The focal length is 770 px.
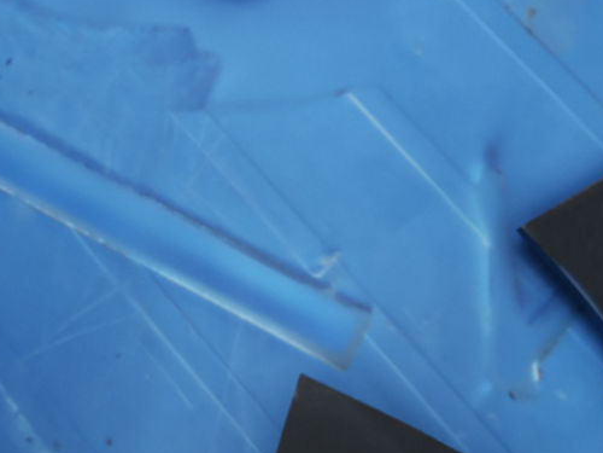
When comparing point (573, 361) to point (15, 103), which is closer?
point (573, 361)

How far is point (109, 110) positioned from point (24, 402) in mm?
103

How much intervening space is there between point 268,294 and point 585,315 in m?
0.10

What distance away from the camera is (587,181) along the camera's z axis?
251 mm

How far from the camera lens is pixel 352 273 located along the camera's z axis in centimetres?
25.5

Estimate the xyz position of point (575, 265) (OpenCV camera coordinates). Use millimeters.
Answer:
(85, 12, 232)

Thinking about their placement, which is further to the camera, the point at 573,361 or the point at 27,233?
the point at 27,233

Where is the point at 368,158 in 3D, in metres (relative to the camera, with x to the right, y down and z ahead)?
(0.023, -0.023, 0.261)

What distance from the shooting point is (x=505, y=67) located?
26.1cm

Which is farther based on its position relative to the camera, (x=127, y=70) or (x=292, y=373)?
(x=127, y=70)

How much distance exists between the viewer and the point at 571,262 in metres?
0.23

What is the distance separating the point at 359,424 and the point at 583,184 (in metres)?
0.11

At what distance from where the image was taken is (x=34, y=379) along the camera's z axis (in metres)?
0.26

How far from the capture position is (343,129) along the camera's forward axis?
26.4 centimetres

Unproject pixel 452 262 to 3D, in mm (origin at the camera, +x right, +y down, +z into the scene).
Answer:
(50, 12, 252)

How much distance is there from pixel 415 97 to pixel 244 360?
10.6cm

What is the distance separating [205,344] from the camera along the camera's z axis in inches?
10.08

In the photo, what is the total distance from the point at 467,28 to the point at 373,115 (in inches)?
1.76

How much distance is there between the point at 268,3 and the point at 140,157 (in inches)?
2.77

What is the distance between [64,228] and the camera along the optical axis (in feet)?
0.88

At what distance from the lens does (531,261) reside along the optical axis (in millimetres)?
249
